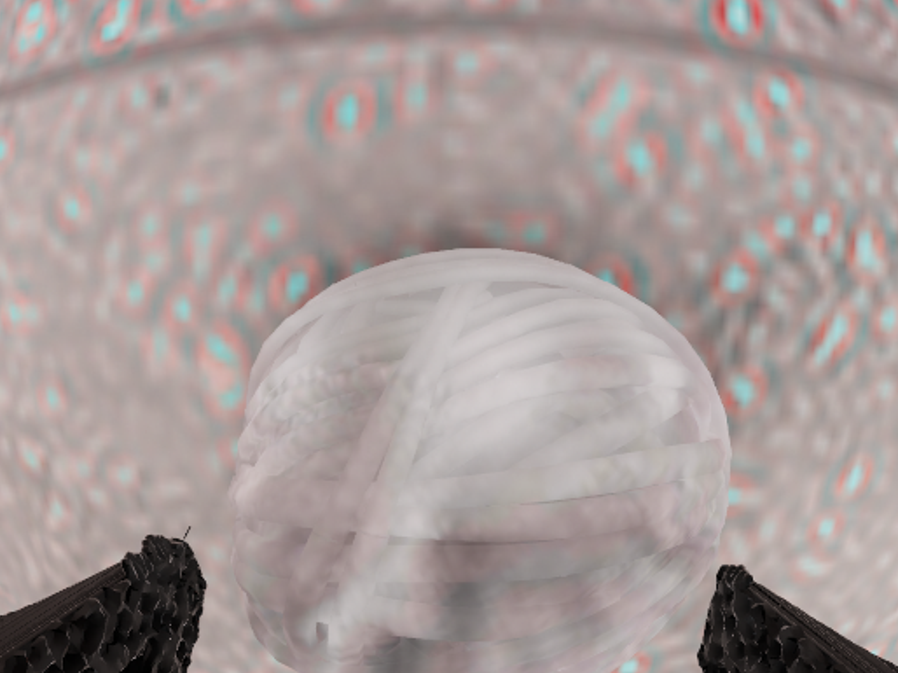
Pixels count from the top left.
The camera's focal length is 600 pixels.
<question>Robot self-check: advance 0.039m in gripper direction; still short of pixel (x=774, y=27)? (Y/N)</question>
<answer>Y</answer>
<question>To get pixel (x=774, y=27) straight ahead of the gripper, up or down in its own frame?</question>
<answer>Shift up.</answer>
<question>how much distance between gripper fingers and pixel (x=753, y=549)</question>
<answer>0.086m.</answer>
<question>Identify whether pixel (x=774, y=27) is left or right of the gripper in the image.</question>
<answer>For pixel (x=774, y=27), it's right.</answer>
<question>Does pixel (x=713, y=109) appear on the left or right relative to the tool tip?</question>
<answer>Right.</answer>
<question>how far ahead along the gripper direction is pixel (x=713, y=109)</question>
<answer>Roughly 0.053m.</answer>
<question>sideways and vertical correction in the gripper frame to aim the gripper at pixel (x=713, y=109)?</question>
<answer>Aligning the claw with pixel (x=713, y=109) in the tool frame takes 0.053m right and 0.078m up.</answer>
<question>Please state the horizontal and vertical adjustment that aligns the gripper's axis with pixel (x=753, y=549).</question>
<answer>It's 0.075m right and 0.023m down in the gripper's frame.</answer>
